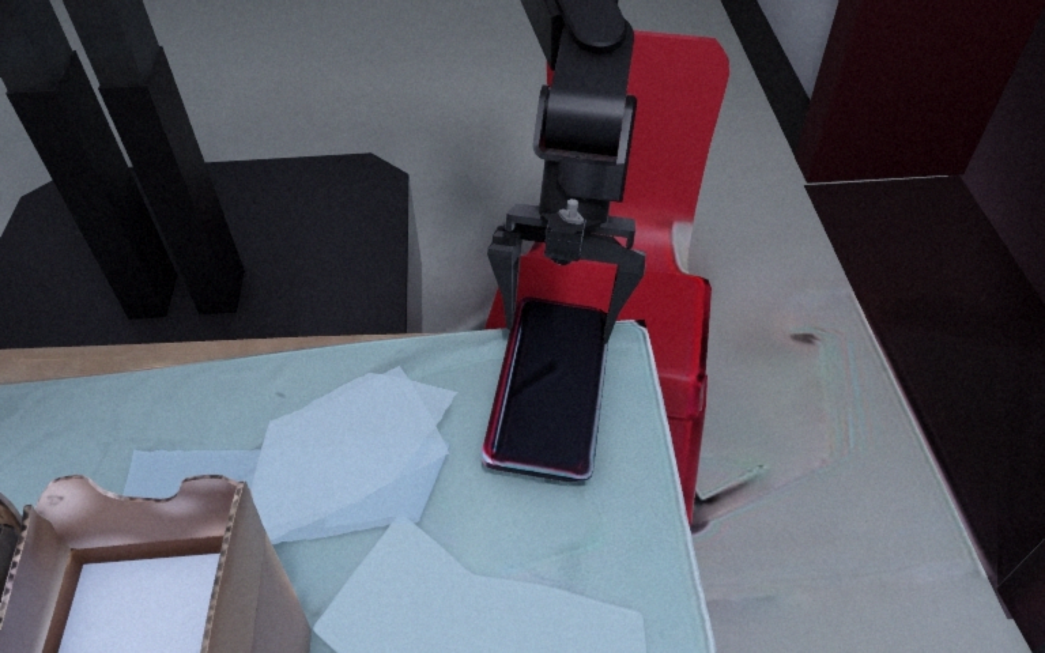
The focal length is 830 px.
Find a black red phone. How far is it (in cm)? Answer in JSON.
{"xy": [535, 384], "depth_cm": 67.3}
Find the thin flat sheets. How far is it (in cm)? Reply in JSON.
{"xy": [381, 438], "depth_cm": 61.5}
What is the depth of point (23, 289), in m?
1.167
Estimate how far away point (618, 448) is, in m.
0.663
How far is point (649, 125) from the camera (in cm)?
108.8
